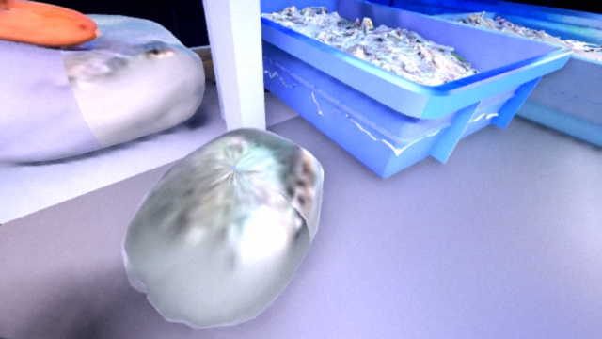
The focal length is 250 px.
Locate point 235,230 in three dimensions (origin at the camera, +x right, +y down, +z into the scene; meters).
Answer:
(-0.026, 0.024, 0.098)

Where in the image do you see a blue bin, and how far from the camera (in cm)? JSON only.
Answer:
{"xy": [374, 101], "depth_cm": 18.9}

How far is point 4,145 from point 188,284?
0.602 ft

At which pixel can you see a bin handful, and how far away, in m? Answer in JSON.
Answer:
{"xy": [431, 70], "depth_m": 0.308}

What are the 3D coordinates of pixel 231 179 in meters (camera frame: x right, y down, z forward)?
(-0.032, 0.005, 0.114)

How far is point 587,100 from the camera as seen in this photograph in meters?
0.286

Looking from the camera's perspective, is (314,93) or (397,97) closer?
(397,97)

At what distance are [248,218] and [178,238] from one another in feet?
0.091

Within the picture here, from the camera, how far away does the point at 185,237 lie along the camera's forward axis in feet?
0.314

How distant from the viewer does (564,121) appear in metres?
0.309

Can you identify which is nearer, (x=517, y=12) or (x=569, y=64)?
(x=569, y=64)

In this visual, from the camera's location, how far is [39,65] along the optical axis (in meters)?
0.167

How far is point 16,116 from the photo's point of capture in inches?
6.13

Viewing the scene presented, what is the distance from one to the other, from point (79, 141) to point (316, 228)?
0.187 m

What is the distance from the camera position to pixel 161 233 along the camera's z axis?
9.7 centimetres

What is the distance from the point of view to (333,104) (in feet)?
0.764

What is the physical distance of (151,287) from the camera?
0.317 feet

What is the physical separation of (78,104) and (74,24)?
0.179 ft

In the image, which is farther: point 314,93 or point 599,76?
point 599,76
